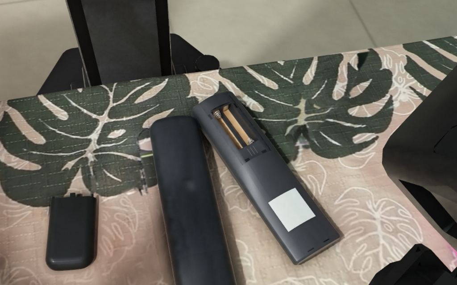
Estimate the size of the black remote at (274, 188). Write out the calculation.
True size ≈ 17.3 cm
Opposite edges: (210, 96), (318, 252)
Size in the image = √((318 - 210)² + (252 - 96)²) = 190 px
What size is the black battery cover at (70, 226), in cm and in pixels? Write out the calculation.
True size ≈ 6.6 cm
Opposite edges: (69, 270), (72, 192)
Size in the image = √((72 - 69)² + (270 - 192)²) = 78 px
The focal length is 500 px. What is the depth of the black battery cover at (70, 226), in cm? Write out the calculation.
Depth = focal length × true size / size in the image = 500 × 6.6 / 78 = 42.3 cm
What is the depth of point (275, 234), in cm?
41.2
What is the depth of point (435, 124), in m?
0.153
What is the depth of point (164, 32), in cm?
79.5
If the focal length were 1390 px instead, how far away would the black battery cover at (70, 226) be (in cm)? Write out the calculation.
Depth = focal length × true size / size in the image = 1390 × 6.6 / 78 = 117.6 cm
